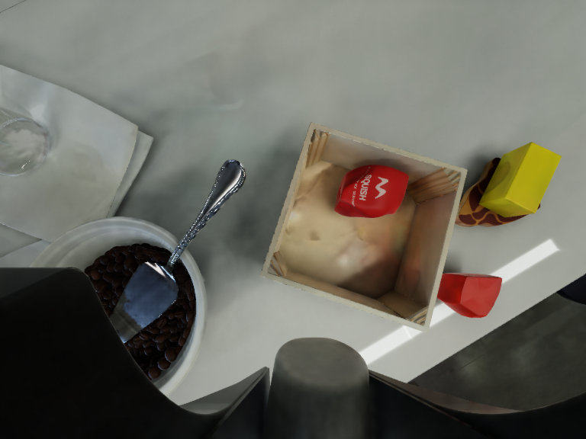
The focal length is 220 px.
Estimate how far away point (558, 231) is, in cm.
23.2
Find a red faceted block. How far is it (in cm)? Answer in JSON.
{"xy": [478, 288], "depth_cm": 18.9}
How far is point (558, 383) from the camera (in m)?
1.000
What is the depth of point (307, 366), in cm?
8.5
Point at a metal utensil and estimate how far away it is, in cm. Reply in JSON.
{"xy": [136, 313], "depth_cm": 20.1}
